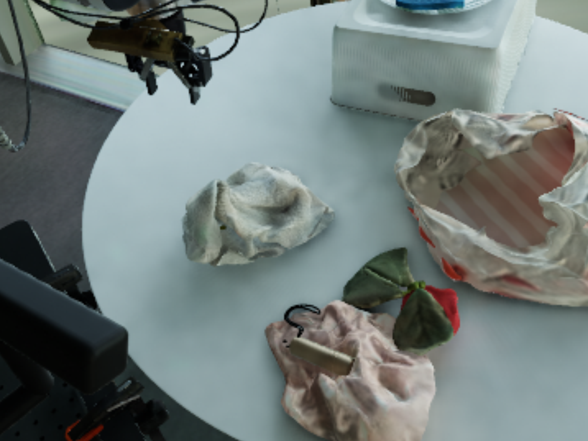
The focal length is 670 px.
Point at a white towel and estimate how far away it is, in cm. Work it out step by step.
Pixel: (268, 195)
Opposite edges: (185, 247), (306, 187)
Apparent size = √((306 − 185)² + (247 − 187)²) = 135 px
True size ≈ 20.0 cm
Depth = focal length × true size ÷ apparent size = 670 × 20.0 ÷ 135 = 99.3 cm
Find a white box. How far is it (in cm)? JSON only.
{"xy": [406, 45], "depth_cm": 106.8}
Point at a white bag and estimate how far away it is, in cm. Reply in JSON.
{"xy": [482, 222], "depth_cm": 97.5}
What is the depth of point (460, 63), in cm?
104.1
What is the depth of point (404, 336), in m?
0.804
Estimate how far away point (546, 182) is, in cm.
100.6
